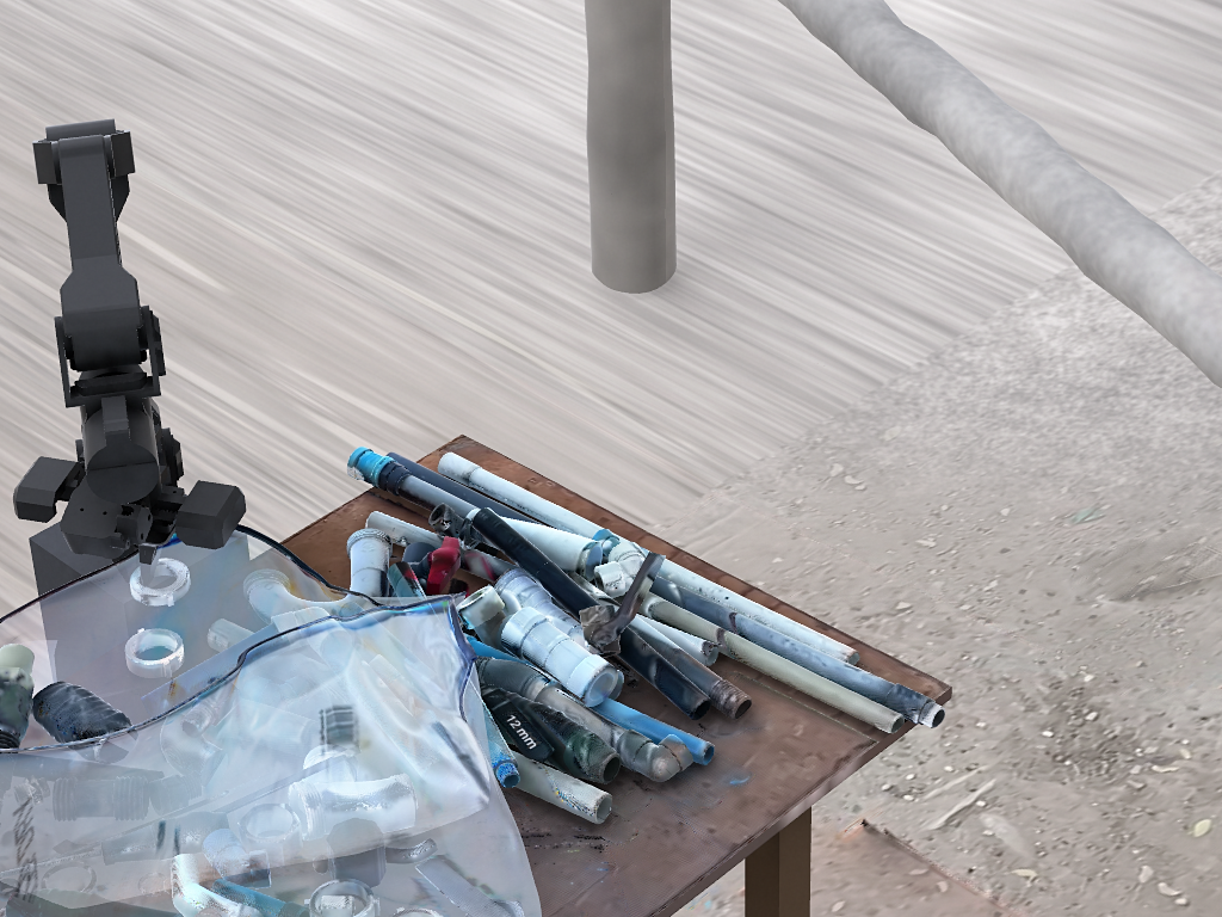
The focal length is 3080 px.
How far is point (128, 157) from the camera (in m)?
2.608
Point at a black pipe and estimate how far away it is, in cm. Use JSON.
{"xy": [554, 577], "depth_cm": 262.8}
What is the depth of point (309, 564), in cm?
274.2
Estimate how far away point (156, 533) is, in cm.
254.6
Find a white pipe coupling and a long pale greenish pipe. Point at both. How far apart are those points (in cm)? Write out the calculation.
White pipe coupling: pixel (575, 663), depth ≈ 253.1 cm
Long pale greenish pipe: pixel (806, 684), depth ≈ 256.8 cm
Offset across the image ≈ 19.3 cm
Depth offset = 256.8 - 253.1 = 3.7 cm
Straight-line distance = √(offset across the image² + depth offset²) = √(19.3² + 3.7²) = 19.7 cm
